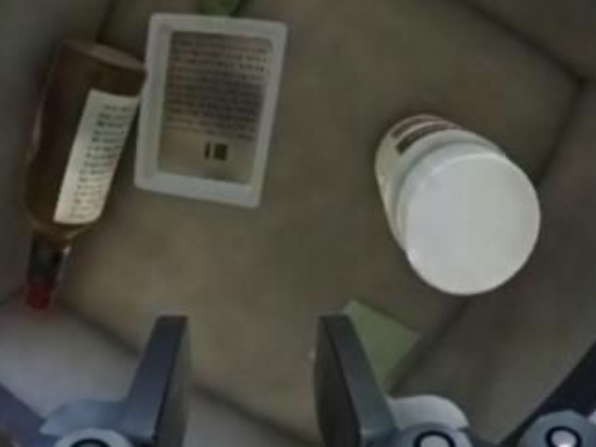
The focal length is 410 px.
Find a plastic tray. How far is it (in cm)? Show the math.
Location: (216, 67)
Edges: (194, 197), (219, 17)
Apparent size = sqrt((219 - 194)^2 + (197 - 17)^2) = 182 px
Physical size ≈ 9.6 cm
Distance from the camera = focal length * physical size / apparent size = 410 * 9.6 / 182 = 21.6 cm
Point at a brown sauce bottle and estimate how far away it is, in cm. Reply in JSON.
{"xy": [102, 78], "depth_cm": 18.5}
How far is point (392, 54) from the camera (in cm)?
19.2
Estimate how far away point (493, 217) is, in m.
0.107
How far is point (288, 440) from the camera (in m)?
0.258
